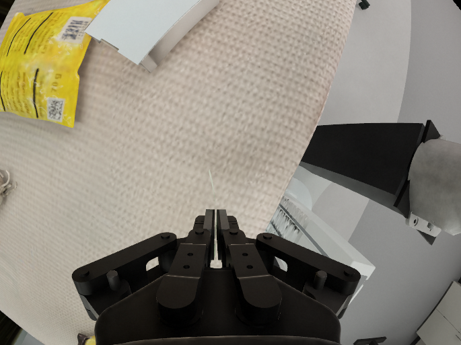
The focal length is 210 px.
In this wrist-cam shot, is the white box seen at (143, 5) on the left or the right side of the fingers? Should be left.
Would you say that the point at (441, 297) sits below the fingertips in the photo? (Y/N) Y.
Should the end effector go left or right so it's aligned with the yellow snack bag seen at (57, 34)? Pretty sure it's left.
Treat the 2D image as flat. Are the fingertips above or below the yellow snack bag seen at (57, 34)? In the 2D image, the fingertips are below the yellow snack bag seen at (57, 34).
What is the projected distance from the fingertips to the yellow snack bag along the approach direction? Approximately 2.1 inches.
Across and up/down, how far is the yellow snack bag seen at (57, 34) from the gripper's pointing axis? You'd move 7.4 inches to the left and 8.1 inches up.
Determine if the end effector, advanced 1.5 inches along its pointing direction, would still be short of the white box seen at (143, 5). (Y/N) Y
